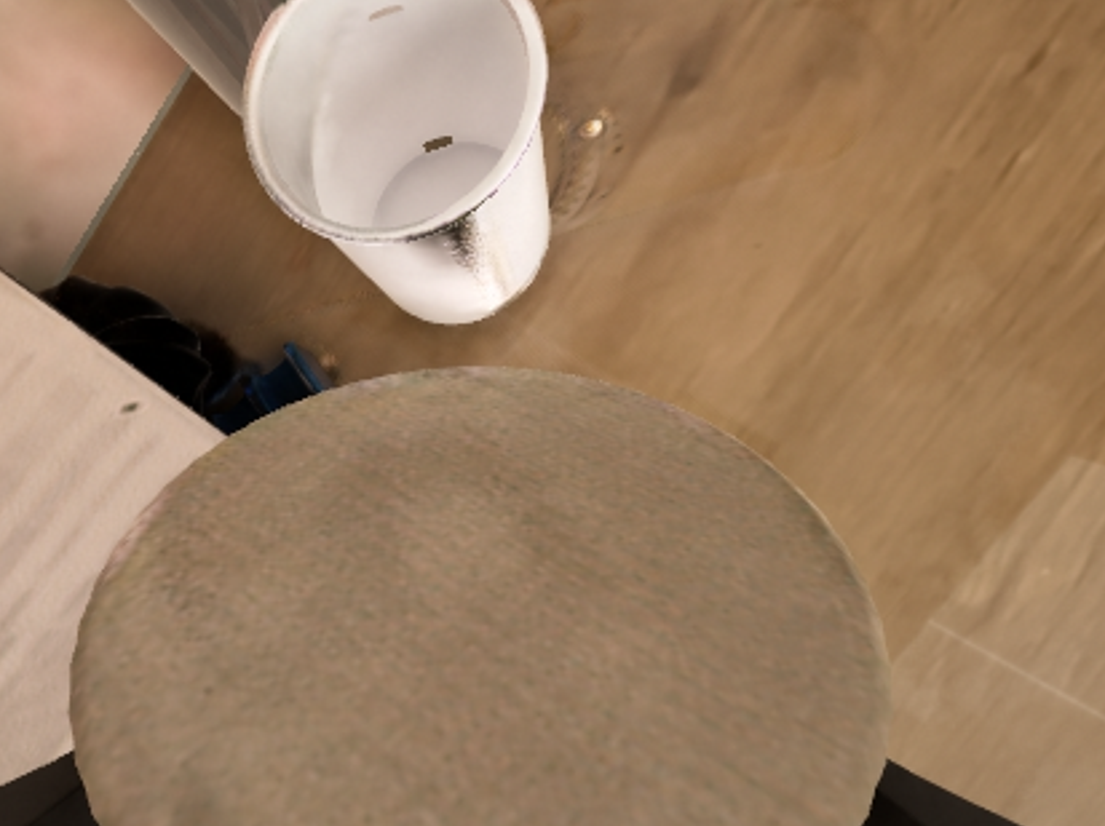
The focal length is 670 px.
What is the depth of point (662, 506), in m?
0.085
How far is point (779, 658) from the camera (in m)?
0.068
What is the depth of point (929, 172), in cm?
24.6
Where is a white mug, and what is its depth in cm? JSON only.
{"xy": [458, 97], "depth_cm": 24.0}
